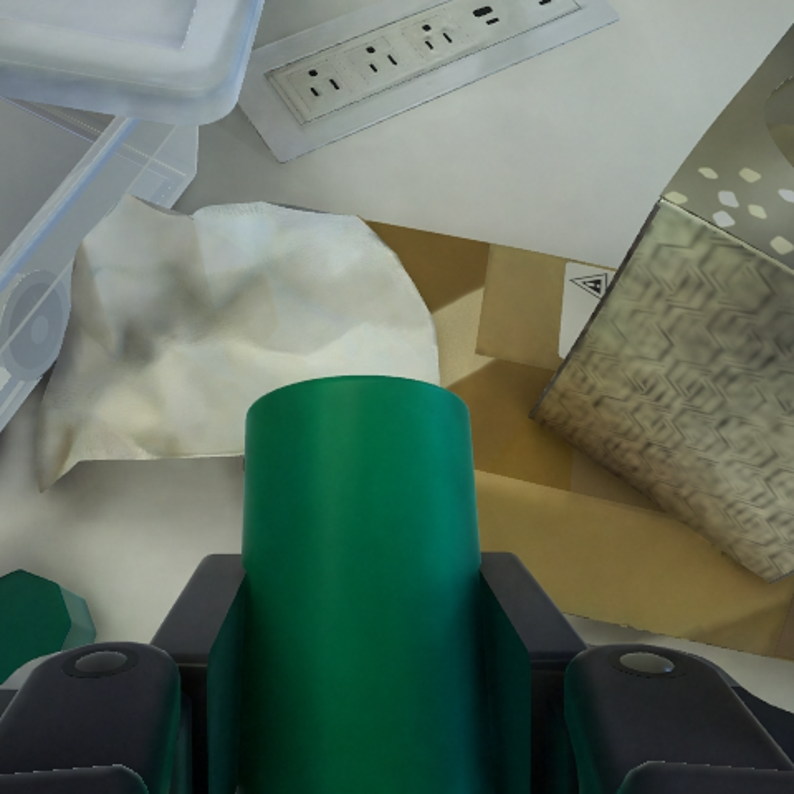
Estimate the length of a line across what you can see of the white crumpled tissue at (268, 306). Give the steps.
Real span ≈ 15.6 cm
Edge pixels: (61, 346), (411, 280)
Span in pixels = √((411 − 61)² + (346 − 280)²) = 356 px
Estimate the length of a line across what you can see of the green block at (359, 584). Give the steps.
Real span ≈ 2.7 cm
Edge pixels: (246, 584), (479, 584)
Span in pixels = 479 − 246 = 233 px
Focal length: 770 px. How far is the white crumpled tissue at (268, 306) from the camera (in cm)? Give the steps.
Distance from the camera = focal length × real span ÷ span in pixels = 770 × 15.6 ÷ 356 = 33.7 cm
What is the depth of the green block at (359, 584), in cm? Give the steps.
Distance from the camera = focal length × real span ÷ span in pixels = 770 × 2.7 ÷ 233 = 8.9 cm
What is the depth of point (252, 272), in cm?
32.0
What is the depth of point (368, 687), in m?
0.080
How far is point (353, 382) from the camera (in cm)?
9.2
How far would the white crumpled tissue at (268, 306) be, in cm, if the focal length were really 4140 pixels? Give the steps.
Distance from the camera = focal length × real span ÷ span in pixels = 4140 × 15.6 ÷ 356 = 181.4 cm
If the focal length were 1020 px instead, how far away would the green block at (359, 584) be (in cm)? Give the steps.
Distance from the camera = focal length × real span ÷ span in pixels = 1020 × 2.7 ÷ 233 = 11.8 cm
